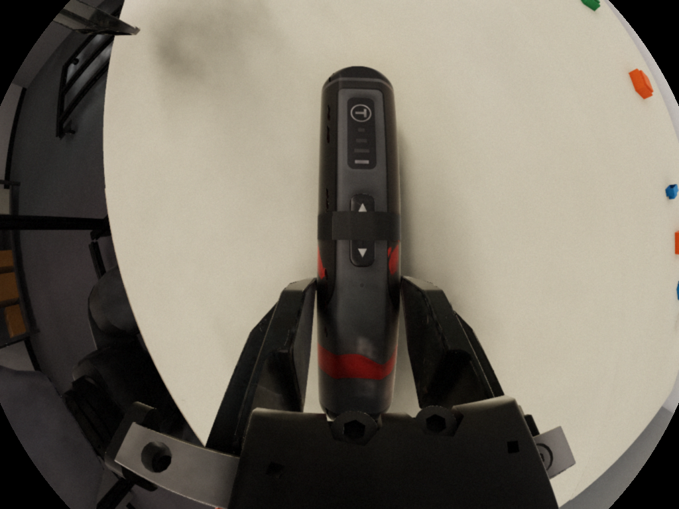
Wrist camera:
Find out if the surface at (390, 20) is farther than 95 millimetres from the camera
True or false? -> True.
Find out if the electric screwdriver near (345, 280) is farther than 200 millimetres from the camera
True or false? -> False.
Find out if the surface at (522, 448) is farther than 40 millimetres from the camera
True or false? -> False.
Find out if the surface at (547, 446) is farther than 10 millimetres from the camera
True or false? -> True.
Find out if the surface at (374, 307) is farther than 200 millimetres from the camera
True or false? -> False.
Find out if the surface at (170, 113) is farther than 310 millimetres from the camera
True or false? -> False.
